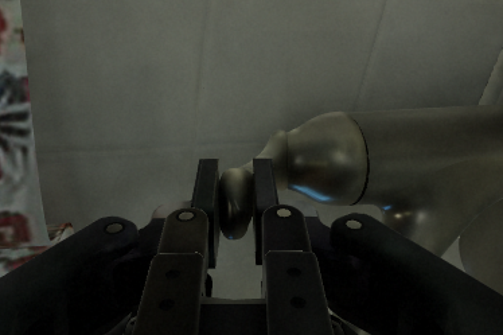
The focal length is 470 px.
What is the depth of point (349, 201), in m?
0.244
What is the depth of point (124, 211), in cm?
31.2
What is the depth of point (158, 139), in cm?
29.1
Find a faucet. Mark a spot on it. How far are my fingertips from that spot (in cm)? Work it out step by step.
Where the fingertips would meet: pixel (237, 183), depth ≈ 17.8 cm
Faucet: pixel (453, 186), depth ≈ 25.2 cm
Forward = object depth − fingertip depth = 25.2 − 17.8 = 7.4 cm
Right of the fingertips ≈ 11.5 cm
Down from the fingertips ≈ 1.5 cm
Distance = √(forward² + right² + down²) = √(7.4² + 11.5² + 1.5²) = 13.8 cm
